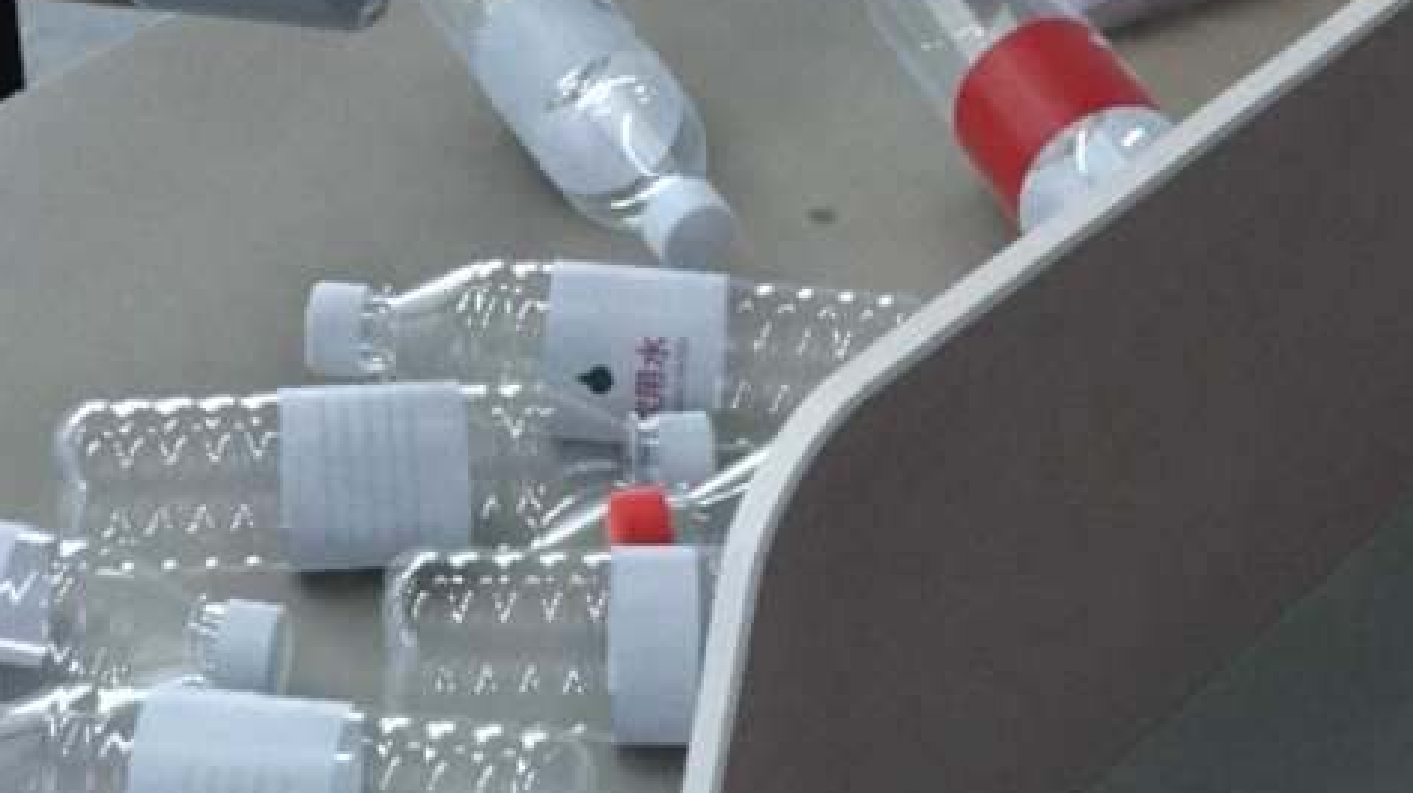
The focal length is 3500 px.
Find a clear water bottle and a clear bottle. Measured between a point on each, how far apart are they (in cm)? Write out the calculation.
Clear water bottle: pixel (597, 99), depth ≈ 125.5 cm
Clear bottle: pixel (1000, 13), depth ≈ 129.5 cm
Offset across the image ≈ 15.3 cm
Depth offset = 129.5 - 125.5 = 4.0 cm
Straight-line distance = √(offset across the image² + depth offset²) = √(15.3² + 4.0²) = 15.8 cm
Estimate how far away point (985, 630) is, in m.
0.791
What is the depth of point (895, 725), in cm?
77.7
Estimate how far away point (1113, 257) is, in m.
0.752
